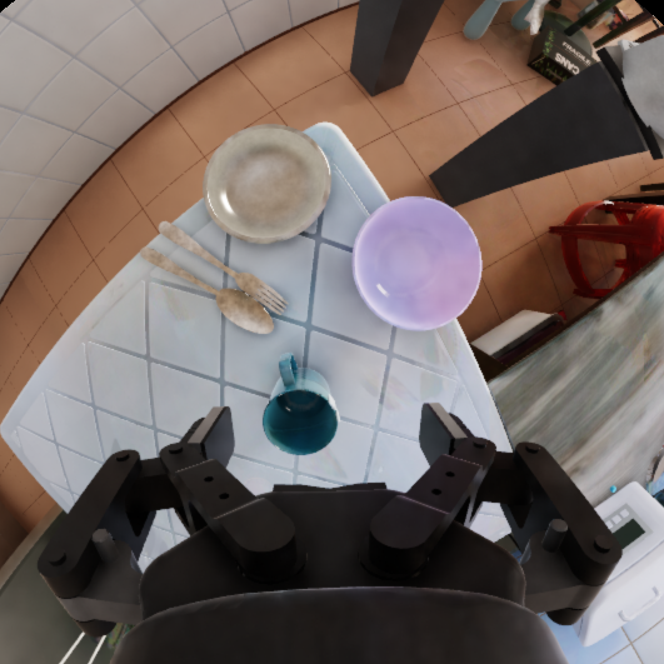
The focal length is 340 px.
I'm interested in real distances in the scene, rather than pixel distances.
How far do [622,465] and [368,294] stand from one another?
2.256 feet

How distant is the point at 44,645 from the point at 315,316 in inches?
40.35

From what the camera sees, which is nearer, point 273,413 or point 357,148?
point 273,413

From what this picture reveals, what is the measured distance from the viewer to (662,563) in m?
0.326

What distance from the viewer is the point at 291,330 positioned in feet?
1.432

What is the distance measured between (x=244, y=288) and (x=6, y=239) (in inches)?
51.07

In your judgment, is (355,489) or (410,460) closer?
(355,489)

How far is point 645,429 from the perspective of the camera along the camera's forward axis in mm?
507

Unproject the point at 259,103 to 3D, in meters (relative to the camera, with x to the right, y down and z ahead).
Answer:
(-0.251, -0.847, 1.053)

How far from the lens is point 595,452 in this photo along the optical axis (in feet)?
1.679

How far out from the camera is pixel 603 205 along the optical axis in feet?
3.406

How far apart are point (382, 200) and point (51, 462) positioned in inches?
27.69

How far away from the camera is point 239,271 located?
41.6 cm

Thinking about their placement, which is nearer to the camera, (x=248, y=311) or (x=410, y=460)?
(x=248, y=311)

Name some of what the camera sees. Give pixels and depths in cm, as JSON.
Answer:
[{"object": "red plastic stool", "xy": [648, 231], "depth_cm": 68.7}, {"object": "white kitchen appliance", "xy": [609, 602], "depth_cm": 33.6}, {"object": "metal fork", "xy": [169, 230], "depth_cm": 39.5}, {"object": "metal spoon", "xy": [240, 306], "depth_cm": 42.4}, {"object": "dark teal mug", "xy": [299, 409], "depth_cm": 45.5}, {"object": "light purple bowl", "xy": [397, 280], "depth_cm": 42.4}]

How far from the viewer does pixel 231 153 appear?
0.369 metres

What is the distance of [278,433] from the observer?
1.277 ft

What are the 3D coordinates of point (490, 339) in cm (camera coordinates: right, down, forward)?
(57.0, 1.2, 114.9)
